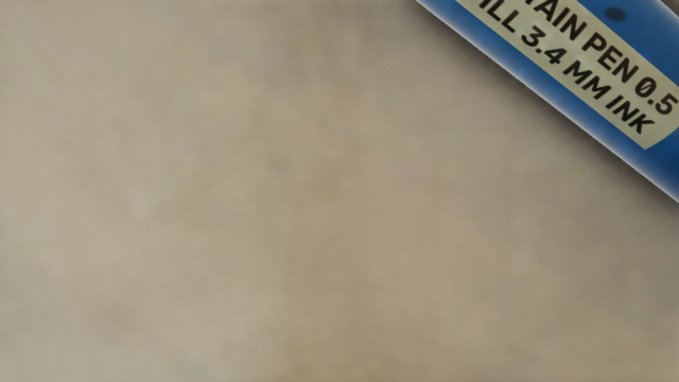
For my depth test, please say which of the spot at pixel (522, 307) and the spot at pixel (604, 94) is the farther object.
The spot at pixel (522, 307)
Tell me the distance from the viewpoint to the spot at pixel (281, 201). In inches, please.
3.0 in
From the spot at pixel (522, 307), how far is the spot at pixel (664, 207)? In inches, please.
0.7 in
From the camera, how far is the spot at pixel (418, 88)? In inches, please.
2.8 in
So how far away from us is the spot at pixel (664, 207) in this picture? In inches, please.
2.9 in
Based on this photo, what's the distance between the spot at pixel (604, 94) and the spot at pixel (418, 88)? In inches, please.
0.7 in
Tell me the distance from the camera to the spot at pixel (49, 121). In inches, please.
2.9 in
